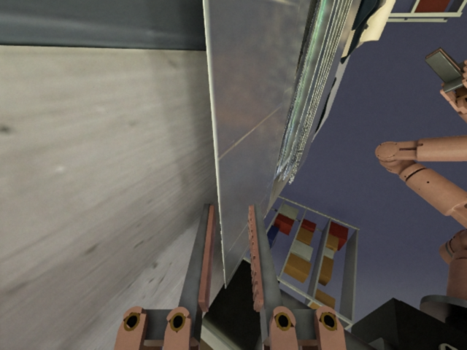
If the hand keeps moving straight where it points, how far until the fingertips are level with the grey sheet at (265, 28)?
Roughly 1.5 in.
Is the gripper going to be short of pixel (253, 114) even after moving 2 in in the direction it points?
No.
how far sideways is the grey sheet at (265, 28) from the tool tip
Right: 0.7 in.
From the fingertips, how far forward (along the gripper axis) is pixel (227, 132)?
Roughly 0.2 in.
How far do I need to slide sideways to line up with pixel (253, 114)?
Right: 0.5 in.
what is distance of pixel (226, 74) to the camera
Roughly 3.0 in.
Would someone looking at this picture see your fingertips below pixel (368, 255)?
No.
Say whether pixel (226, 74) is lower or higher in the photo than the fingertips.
Higher.
